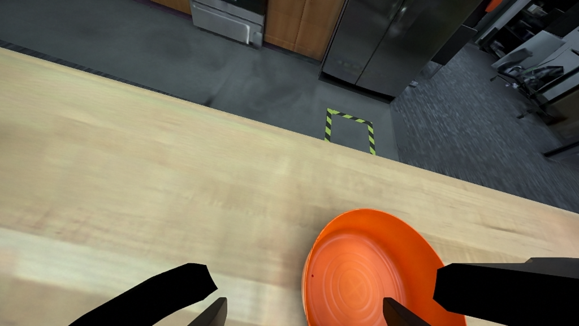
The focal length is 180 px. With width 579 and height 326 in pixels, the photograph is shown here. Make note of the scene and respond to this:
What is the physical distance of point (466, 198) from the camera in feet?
0.818

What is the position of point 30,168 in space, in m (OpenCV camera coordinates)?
(-0.225, 0.005, 0.157)

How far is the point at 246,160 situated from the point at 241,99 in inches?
61.03

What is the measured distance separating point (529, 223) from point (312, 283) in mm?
328

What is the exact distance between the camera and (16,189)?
0.148 metres

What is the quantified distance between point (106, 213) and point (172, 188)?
0.050 meters

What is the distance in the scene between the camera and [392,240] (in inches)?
6.73

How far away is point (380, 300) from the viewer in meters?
0.161

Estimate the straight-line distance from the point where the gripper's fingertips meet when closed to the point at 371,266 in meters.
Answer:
0.104

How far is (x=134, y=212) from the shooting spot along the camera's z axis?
157mm

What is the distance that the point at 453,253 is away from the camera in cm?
20.3

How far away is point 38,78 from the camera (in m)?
0.202

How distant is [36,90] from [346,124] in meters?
1.782

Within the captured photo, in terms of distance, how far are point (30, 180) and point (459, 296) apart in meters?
0.270

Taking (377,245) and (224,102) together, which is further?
(224,102)

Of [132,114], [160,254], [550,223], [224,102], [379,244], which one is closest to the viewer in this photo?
[160,254]

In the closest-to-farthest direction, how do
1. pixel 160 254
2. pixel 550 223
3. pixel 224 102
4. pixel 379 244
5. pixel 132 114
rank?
pixel 160 254 < pixel 379 244 < pixel 132 114 < pixel 550 223 < pixel 224 102

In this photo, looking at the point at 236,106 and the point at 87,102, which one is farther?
the point at 236,106

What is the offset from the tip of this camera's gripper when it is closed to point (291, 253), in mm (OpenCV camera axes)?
(-7, 4, 67)

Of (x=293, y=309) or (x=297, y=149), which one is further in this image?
(x=297, y=149)

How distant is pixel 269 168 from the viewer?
0.207 m

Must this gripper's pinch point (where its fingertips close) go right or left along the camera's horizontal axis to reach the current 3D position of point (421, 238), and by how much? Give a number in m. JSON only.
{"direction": "right", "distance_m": 0.102}

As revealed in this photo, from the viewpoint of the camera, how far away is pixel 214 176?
18.9 centimetres

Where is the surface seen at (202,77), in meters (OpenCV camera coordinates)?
(-0.782, -0.767, 1.630)

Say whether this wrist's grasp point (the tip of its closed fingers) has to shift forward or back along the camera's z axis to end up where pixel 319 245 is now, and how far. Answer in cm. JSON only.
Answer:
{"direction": "forward", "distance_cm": 7.1}

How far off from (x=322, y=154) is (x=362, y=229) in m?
0.098

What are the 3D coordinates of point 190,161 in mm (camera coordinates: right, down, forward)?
(-104, -2, 191)
